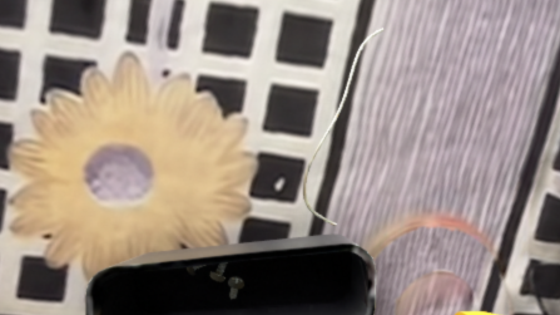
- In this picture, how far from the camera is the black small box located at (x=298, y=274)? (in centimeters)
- Roughly 12.4 cm
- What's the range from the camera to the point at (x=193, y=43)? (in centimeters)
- Roughly 11.7 cm
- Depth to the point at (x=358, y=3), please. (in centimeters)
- Roughly 12.1 cm
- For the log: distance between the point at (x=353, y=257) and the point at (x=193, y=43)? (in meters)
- Roughly 0.080 m
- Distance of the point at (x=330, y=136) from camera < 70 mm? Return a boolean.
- False
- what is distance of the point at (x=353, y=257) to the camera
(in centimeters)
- Roughly 12.0 cm
